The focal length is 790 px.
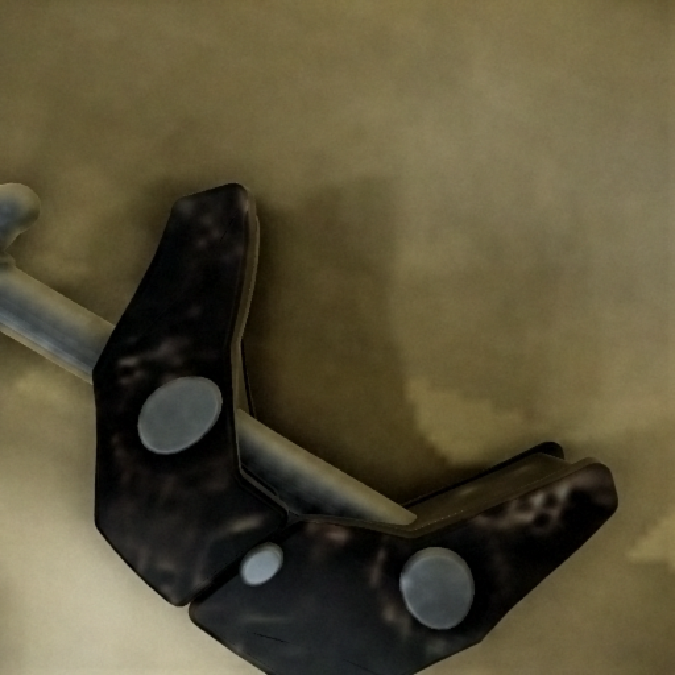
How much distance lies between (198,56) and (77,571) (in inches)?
3.25

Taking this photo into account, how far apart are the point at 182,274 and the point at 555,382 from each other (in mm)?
60

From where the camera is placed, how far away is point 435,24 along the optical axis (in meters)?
0.122

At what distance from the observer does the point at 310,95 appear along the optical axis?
122 millimetres

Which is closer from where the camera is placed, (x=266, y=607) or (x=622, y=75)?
(x=266, y=607)

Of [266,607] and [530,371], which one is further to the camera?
[530,371]

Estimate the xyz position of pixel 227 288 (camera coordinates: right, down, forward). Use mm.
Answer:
(-14, -7, 104)

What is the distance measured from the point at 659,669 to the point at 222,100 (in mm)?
113

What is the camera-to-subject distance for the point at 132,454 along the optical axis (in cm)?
10.1

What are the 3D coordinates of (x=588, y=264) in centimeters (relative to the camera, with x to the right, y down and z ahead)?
(3.9, -1.1, 12.3)

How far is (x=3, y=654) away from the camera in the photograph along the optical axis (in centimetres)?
12.5

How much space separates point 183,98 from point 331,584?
0.247ft

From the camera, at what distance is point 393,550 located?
10.0cm

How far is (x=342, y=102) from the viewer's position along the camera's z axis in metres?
0.122

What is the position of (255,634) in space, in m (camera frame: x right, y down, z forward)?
(-0.011, 0.039, 0.103)

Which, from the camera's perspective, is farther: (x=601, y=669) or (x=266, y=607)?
(x=601, y=669)

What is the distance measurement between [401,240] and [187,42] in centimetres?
4.5

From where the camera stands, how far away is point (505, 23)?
12.2 cm

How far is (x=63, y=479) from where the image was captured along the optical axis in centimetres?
12.4

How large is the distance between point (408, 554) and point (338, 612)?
0.038 ft

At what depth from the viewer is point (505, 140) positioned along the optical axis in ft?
0.402
